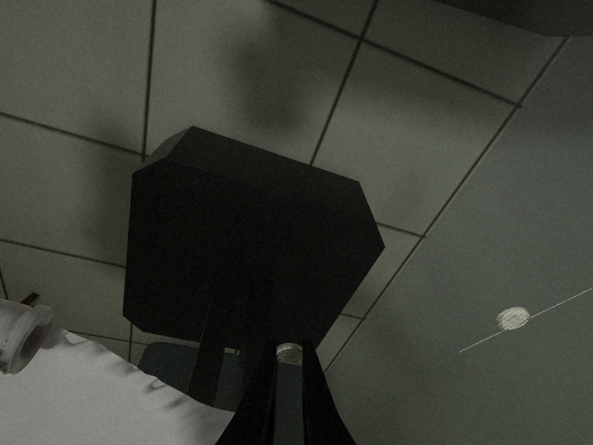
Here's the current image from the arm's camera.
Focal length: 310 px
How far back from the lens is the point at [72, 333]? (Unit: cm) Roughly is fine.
11 centimetres
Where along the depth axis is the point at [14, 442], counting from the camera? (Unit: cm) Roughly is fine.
14 centimetres
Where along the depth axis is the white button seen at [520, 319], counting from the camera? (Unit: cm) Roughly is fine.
11 centimetres
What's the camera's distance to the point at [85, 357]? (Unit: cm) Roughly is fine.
12 centimetres
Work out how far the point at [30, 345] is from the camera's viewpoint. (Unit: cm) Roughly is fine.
10 centimetres
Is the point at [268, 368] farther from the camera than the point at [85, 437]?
nope
